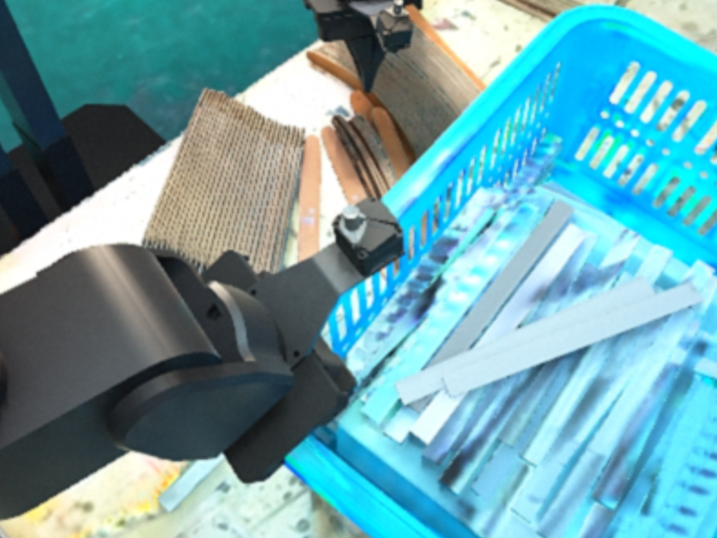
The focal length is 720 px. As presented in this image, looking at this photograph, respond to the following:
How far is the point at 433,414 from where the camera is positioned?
1.727 ft

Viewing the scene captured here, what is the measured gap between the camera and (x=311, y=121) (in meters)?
0.80

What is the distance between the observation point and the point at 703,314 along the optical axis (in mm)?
592

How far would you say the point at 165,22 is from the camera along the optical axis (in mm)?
2101

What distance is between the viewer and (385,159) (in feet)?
2.48

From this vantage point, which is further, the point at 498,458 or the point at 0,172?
the point at 0,172

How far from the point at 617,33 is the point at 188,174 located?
43.4cm

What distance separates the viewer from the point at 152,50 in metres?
2.05

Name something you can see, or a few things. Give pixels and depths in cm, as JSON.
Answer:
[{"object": "pale strip", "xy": [542, 272], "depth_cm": 58.8}, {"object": "grey strip", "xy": [604, 325], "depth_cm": 56.6}]

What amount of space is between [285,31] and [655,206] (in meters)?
1.57

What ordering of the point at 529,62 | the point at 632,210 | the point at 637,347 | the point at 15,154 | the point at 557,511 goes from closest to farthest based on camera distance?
the point at 557,511
the point at 637,347
the point at 529,62
the point at 632,210
the point at 15,154

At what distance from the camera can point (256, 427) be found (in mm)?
347

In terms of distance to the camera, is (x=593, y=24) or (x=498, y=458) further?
(x=593, y=24)

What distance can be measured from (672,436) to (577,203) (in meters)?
0.26

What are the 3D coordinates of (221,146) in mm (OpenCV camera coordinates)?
(-142, -127, 754)

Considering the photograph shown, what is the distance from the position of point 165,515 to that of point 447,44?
0.61m

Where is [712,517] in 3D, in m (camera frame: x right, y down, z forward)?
(0.260, 0.182, 0.523)

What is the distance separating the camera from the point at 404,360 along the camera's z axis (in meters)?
0.55
